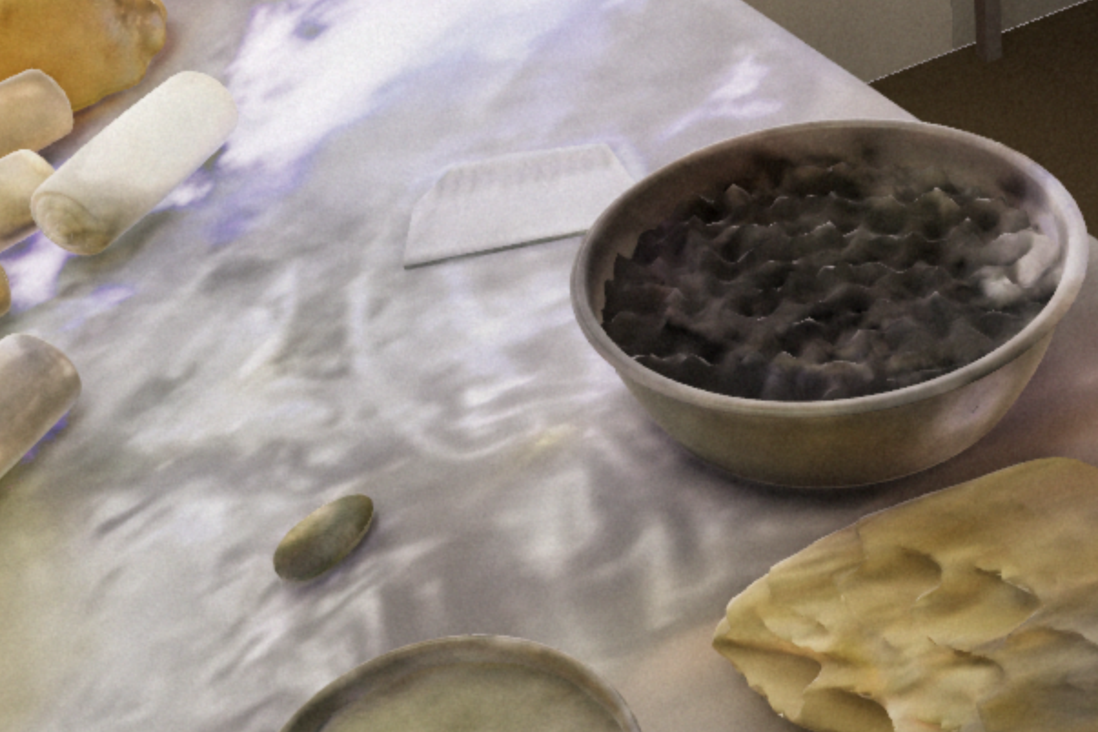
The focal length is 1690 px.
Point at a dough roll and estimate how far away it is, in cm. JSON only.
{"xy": [22, 406], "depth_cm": 97.6}
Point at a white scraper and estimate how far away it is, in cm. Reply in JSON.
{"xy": [507, 213], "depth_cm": 110.7}
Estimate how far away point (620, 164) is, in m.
1.129
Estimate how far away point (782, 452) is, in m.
0.817
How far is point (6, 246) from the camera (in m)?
1.190
